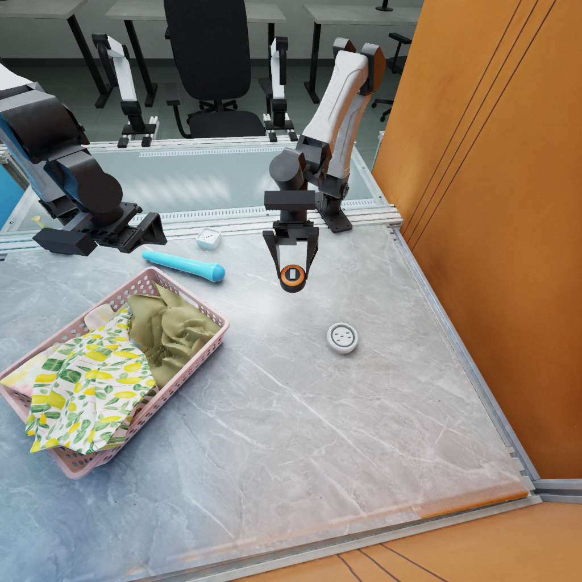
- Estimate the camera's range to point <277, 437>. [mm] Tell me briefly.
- Approximately 522mm.
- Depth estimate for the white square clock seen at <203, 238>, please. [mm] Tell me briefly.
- 789mm or so.
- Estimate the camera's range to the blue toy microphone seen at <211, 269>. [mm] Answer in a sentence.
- It's about 691mm away.
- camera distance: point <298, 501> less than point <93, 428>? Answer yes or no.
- no
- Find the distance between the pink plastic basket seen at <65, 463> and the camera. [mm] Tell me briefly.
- About 417mm from the camera.
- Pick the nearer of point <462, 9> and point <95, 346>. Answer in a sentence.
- The closer one is point <95, 346>.
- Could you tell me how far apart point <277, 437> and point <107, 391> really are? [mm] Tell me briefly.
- 305mm or so.
